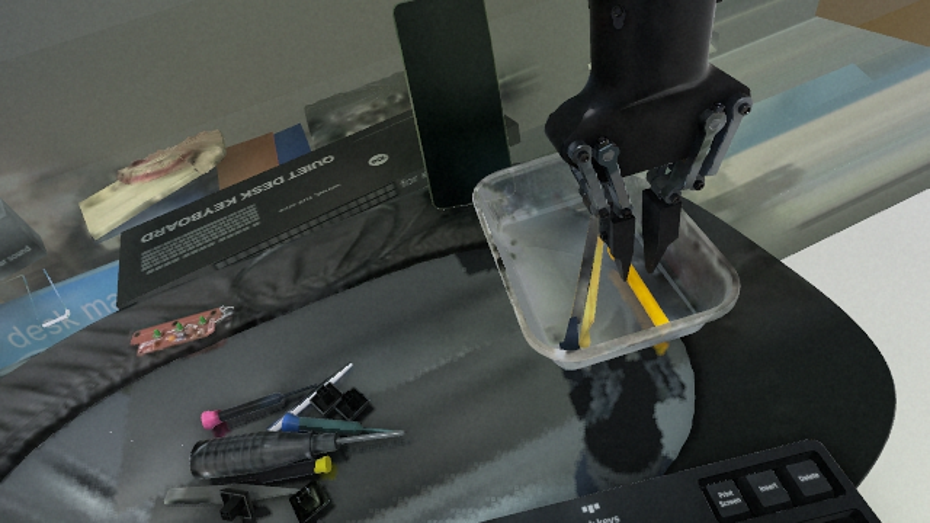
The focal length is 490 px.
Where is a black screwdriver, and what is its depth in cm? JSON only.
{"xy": [253, 452], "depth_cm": 27.3}
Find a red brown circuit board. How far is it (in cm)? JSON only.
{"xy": [169, 337], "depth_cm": 36.7}
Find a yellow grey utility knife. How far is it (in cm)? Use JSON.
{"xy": [592, 265], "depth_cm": 33.3}
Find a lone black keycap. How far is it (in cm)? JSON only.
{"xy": [313, 493], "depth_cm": 26.8}
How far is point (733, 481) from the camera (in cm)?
22.0
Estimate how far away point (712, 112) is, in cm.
22.5
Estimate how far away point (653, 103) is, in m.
0.22
